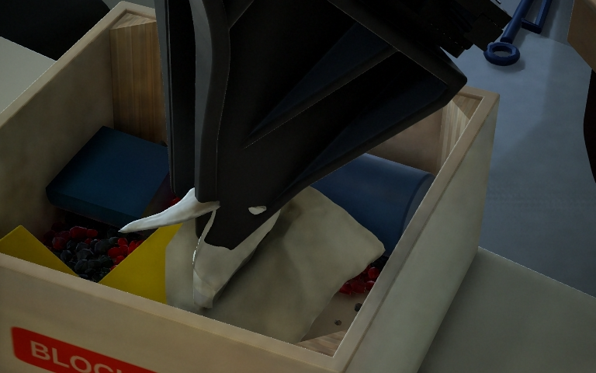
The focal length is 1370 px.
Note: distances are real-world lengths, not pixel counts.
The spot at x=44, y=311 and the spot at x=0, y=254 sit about 1.9cm from each other.
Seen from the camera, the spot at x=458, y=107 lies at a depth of 41.6cm.
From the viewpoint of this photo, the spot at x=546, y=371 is 41.4cm away.
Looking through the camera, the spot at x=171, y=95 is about 34.7cm away.
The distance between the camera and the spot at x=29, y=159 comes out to 41.9cm.
